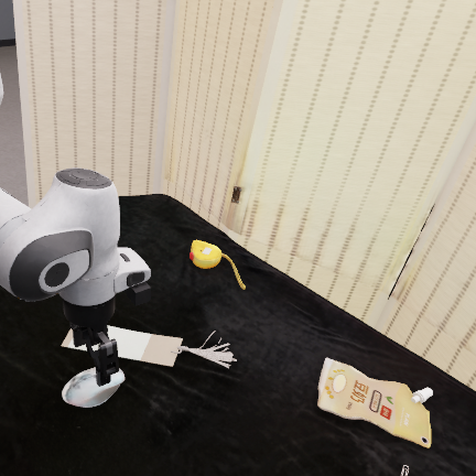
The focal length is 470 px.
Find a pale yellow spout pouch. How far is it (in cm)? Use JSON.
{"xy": [345, 391], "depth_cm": 81.1}
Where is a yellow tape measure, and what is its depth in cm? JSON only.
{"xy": [209, 251], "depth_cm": 112.1}
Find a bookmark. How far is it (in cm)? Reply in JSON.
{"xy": [161, 344], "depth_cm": 90.1}
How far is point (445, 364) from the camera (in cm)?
120.9
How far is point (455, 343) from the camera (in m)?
1.18
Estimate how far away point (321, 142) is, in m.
1.17
